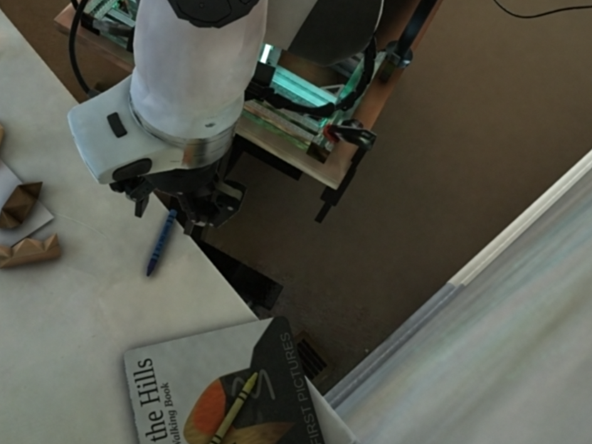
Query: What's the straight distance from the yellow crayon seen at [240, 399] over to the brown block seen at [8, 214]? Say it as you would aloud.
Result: thirty-two centimetres
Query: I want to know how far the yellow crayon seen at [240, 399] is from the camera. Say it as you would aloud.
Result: seventy-one centimetres
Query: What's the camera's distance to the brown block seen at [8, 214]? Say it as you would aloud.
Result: seventy-four centimetres
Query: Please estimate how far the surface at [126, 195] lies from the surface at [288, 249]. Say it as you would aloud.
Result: one hundred thirty-five centimetres
